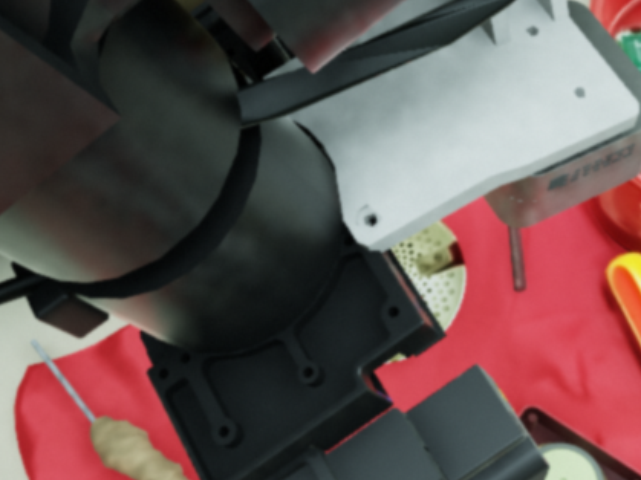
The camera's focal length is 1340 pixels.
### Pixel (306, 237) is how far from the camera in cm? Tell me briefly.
28.0 cm, roughly.

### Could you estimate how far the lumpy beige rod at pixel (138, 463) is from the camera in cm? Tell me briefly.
About 61.2 cm.

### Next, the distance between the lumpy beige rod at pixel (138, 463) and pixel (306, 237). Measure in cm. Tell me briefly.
approx 35.6 cm

